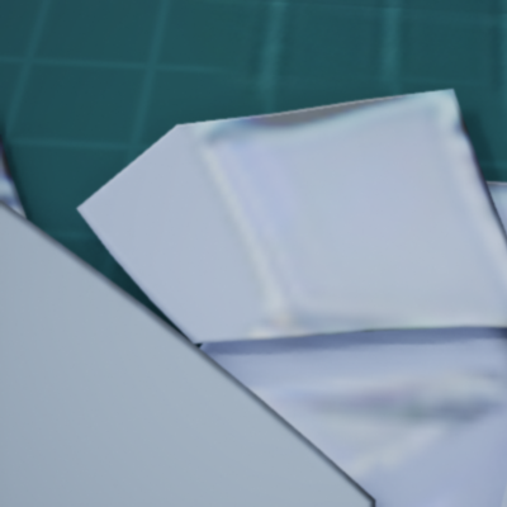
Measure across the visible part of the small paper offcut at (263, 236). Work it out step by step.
Real size ≈ 7.2 cm
Edge pixels: (111, 255), (496, 208)
Apparent size = √((496 - 111)² + (255 - 208)²) = 388 px
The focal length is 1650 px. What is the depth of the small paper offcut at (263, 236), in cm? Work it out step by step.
Distance from the camera = focal length · real size / apparent size = 1650 · 7.2 / 388 = 30.6 cm
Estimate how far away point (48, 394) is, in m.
0.27
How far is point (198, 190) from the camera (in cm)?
31.1
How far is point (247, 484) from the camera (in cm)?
26.0
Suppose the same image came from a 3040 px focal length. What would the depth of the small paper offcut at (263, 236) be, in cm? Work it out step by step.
Distance from the camera = focal length · real size / apparent size = 3040 · 7.2 / 388 = 56.4 cm
